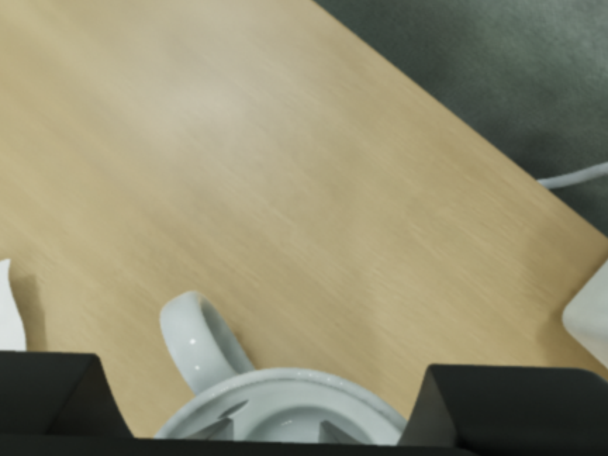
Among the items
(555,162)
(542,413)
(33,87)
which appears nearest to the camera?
(542,413)

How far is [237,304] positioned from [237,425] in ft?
0.21

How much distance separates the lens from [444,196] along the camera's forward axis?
9.76 inches

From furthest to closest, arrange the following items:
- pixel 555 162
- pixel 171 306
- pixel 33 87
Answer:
pixel 555 162 → pixel 33 87 → pixel 171 306

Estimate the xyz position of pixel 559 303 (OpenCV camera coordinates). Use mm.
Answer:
(131, 39, 250)

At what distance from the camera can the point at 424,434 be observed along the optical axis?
0.178 ft

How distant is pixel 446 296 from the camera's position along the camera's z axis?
0.810 ft

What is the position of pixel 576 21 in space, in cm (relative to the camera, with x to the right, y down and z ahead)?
(15.5, -11.8, 27.3)

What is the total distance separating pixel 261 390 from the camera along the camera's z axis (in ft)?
0.49

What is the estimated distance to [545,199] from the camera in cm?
25.1

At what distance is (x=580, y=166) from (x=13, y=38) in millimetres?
398

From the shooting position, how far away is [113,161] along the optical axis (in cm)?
24.0

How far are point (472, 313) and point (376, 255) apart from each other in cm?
5.7

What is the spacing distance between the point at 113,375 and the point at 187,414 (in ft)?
0.41

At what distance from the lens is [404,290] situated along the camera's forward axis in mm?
246

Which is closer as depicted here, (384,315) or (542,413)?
(542,413)

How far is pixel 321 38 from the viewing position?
0.810ft

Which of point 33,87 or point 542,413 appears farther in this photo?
point 33,87

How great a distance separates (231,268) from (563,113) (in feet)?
0.87

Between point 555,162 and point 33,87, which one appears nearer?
point 33,87

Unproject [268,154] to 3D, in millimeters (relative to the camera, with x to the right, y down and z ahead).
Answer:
(-19, -38, 244)

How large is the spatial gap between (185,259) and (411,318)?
0.390ft

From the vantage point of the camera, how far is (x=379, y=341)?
24.4 cm
